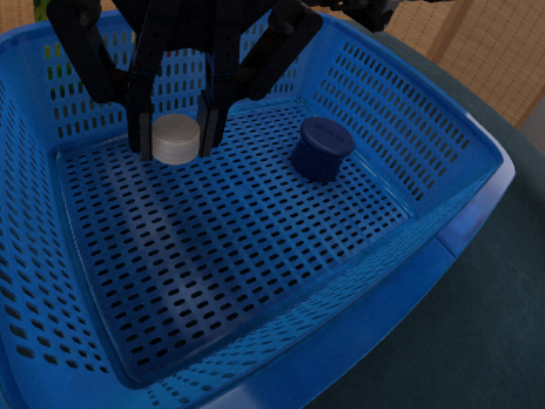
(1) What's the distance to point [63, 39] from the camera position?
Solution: 10.2 centimetres
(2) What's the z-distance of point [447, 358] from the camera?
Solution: 19.8 centimetres
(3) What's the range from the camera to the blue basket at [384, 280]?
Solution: 10.3 centimetres
